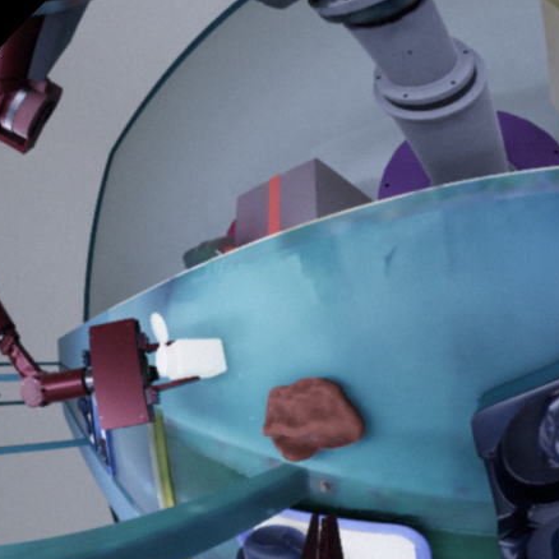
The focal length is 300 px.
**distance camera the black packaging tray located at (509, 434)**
Somewhere near 151 mm.

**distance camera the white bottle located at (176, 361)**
Somewhere near 395 mm.

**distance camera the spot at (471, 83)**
Somewhere near 249 mm.

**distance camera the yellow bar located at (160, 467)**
Somewhere near 570 mm.

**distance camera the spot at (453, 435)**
Somewhere near 208 mm.

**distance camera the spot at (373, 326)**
Somewhere near 286 mm.

